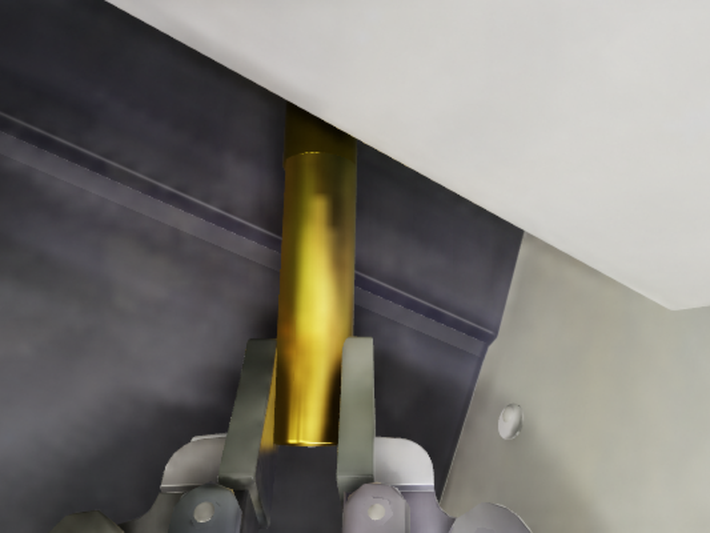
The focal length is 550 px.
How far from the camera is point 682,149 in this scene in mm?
68

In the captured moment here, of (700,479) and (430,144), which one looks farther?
(700,479)

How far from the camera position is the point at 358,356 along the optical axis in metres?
0.127

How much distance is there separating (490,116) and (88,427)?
0.411ft

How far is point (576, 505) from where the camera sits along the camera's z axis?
14.1cm

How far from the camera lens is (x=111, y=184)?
147mm

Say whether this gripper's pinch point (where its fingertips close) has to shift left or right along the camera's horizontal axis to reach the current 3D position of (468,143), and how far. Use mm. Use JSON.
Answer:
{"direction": "right", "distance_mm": 26}

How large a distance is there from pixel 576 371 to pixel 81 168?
14.6 centimetres

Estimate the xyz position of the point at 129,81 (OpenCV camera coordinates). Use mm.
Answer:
(-60, -49, 149)

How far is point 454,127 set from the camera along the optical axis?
0.254 feet

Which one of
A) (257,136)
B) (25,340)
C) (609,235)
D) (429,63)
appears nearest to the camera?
(429,63)

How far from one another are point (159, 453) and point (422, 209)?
10.5cm

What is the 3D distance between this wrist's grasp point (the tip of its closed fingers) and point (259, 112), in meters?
0.076

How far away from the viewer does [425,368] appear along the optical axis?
17.8 centimetres

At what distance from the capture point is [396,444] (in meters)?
0.113

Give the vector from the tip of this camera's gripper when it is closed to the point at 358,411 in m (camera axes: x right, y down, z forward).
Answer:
(0.011, 0.005, -0.024)

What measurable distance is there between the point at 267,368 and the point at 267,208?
2.06 inches

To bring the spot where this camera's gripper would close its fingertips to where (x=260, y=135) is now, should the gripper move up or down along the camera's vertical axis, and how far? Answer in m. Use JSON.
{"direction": "up", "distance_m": 0.063}

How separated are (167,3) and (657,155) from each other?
0.217 ft

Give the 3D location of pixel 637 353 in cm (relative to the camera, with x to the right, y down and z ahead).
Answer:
(7.4, 2.3, 14.2)

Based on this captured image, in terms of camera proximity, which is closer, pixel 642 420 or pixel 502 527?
pixel 502 527

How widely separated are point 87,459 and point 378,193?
10.9 cm

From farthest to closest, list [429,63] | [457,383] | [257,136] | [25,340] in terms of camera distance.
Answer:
[457,383]
[257,136]
[25,340]
[429,63]

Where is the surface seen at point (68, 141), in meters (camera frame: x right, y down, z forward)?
(-0.072, -0.031, 0.141)

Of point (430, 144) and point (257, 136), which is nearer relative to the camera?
point (430, 144)

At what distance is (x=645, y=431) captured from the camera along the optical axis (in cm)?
13.1

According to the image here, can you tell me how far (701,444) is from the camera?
0.118m
